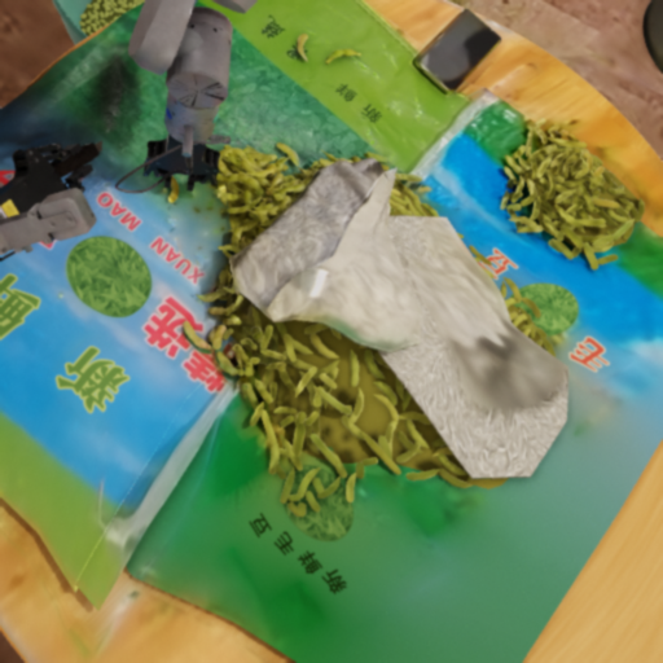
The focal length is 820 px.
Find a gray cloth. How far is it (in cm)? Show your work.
Position in the image: (468, 391)
Opposite edges: (292, 203), (542, 459)
Apparent size = sqrt((542 - 292)**2 + (459 - 203)**2) = 358 px
Actual size ~ 48.2 cm
Distance from the camera = focal length * actual size / apparent size = 820 * 48.2 / 358 = 110.4 cm
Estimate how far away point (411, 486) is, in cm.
106.5
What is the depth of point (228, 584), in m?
0.966
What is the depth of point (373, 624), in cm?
99.8
